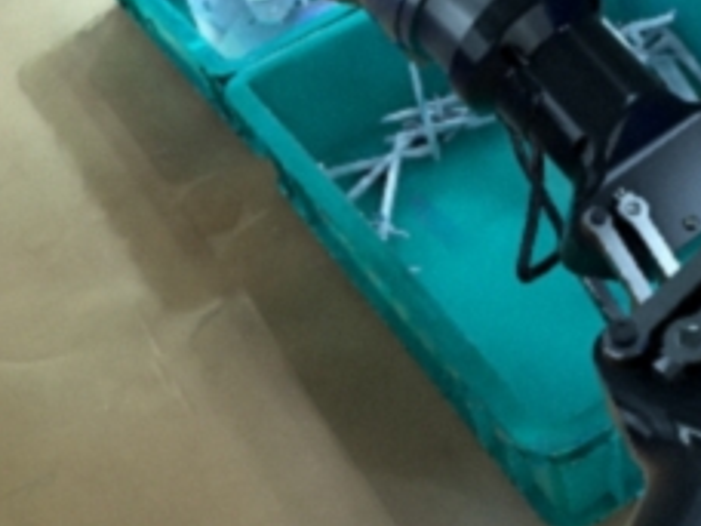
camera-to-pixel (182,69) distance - 30.5 inches
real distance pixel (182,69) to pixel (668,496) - 25.7 inches
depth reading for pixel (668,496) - 7.1 inches
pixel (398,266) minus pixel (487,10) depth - 3.9 inches
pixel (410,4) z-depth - 14.8 inches
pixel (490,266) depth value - 21.5 inches
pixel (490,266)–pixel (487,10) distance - 8.4 inches
